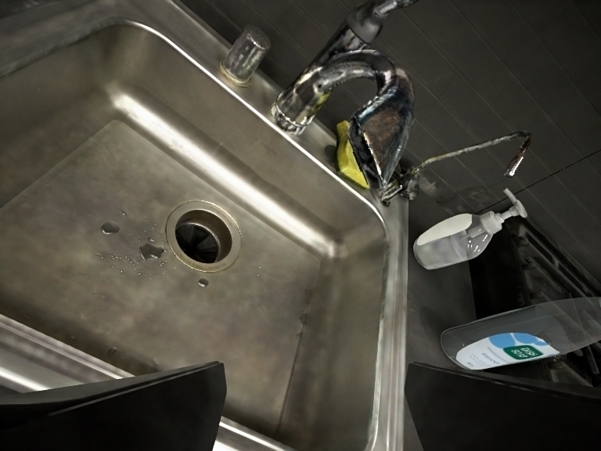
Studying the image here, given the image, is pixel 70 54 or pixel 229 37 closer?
pixel 70 54

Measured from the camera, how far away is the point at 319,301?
559 millimetres

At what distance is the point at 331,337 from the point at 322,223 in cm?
19.7

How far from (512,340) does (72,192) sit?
0.567 meters

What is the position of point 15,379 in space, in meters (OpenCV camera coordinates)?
(-0.173, 0.093, 0.205)

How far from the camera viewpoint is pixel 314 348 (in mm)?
504

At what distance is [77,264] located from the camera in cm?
37.6

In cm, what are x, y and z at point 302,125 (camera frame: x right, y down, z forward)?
(0.3, -14.8, 49.9)

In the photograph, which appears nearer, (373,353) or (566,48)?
(373,353)

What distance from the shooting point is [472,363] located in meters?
0.469

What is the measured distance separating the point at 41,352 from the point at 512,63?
2.140 feet

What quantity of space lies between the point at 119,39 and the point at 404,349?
531 mm

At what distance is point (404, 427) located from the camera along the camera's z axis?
37.8 centimetres

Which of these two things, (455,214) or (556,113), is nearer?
(556,113)

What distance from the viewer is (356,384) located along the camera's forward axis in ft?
1.339

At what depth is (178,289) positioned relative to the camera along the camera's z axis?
43.4 centimetres

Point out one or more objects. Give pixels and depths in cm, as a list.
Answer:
- clear dish soap bottle [563,333]: 38.6 cm
- faucet spout [377,124]: 23.2 cm
- small water filter tap [396,190]: 55.7 cm
- clear soap pump bottle [455,241]: 49.9 cm

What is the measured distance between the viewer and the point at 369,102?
249mm
